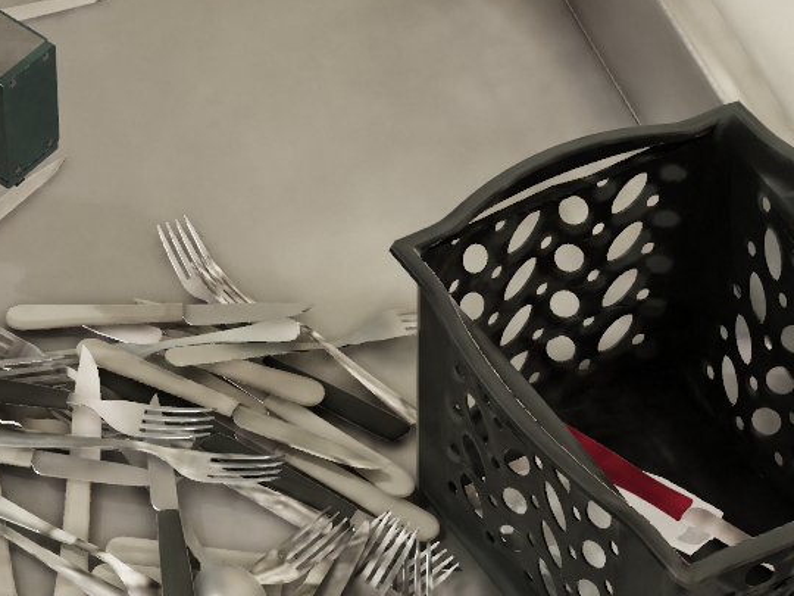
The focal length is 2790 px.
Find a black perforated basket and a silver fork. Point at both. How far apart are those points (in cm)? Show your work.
Black perforated basket: pixel (643, 386), depth ~ 166.5 cm
Silver fork: pixel (271, 574), depth ~ 154.2 cm
Gap in the image plane ~ 24.5 cm
Depth gap = 166.5 - 154.2 = 12.3 cm
Distance = sqrt(gap in the image plane**2 + depth gap**2) = sqrt(24.5**2 + 12.3**2) = 27.4 cm
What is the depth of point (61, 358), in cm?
165.6
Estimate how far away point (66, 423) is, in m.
1.613
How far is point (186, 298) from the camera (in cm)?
169.6
